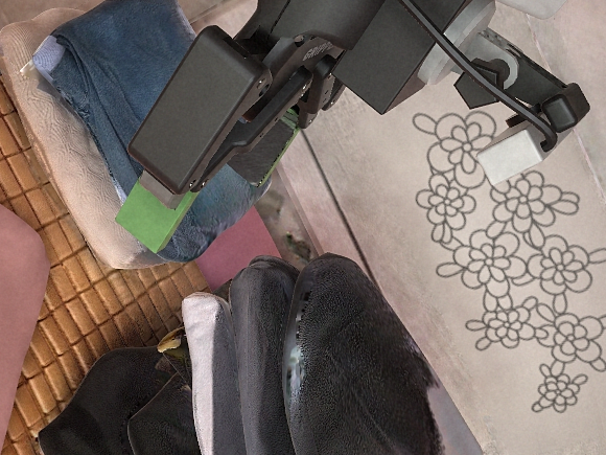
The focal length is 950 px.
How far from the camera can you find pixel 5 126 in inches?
35.33

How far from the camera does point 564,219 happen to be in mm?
1081

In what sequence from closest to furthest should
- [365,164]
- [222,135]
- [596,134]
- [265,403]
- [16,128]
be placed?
[222,135] → [265,403] → [16,128] → [596,134] → [365,164]

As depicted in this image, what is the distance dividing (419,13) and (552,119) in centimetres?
6.6

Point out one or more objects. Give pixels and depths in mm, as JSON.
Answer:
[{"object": "folded black garment", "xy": [394, 421], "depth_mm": 798}]

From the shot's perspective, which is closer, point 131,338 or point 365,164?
point 131,338

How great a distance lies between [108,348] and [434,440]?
0.320 meters

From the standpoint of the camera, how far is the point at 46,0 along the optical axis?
140.5 centimetres

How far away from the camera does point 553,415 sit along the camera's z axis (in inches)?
45.46

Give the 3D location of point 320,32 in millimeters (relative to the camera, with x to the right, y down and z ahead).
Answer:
(6, -72, 356)

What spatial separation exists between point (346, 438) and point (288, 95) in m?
0.418

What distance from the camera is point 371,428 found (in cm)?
76.8

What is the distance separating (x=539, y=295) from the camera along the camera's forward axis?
3.660 ft

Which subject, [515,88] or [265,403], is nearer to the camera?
[515,88]

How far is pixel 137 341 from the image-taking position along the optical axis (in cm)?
94.5

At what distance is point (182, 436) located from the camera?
0.818 metres

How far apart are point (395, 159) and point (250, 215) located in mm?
190

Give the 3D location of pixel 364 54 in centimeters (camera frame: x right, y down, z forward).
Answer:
(2.3, -6.5, 36.1)
